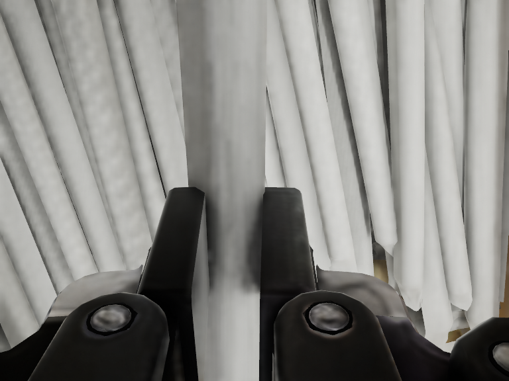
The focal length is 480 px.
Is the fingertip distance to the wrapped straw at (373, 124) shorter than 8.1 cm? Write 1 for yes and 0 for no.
0

